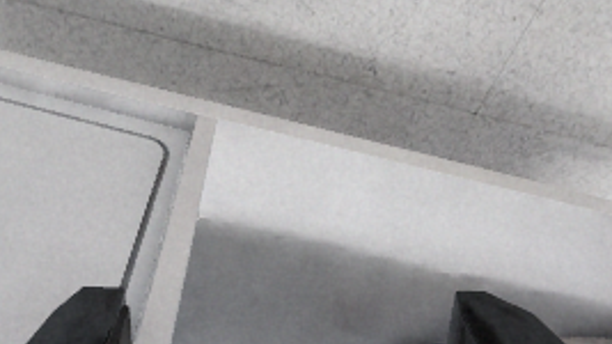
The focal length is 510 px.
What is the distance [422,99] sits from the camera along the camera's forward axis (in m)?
0.389

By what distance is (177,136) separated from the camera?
20.5 centimetres

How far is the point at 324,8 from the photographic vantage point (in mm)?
338

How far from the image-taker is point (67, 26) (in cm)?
33.7

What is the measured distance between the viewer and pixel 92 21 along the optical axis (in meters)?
0.335

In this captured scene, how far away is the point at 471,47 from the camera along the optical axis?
0.362m

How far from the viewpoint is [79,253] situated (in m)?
0.149
